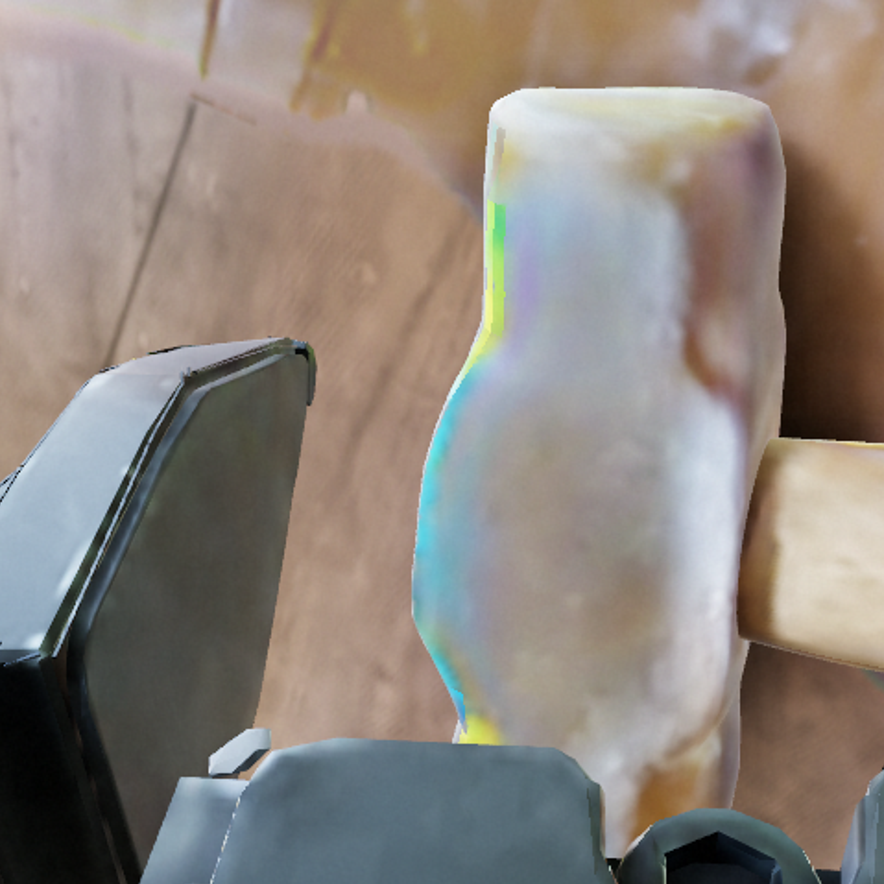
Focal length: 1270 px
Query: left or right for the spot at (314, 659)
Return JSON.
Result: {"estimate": "left"}
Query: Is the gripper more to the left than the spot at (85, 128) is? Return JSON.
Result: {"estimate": false}
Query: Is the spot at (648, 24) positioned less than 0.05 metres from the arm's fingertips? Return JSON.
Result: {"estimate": false}
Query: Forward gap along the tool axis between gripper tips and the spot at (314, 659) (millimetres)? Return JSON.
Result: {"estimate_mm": 59}
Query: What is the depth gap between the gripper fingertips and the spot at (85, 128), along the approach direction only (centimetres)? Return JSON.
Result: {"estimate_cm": 8.2}
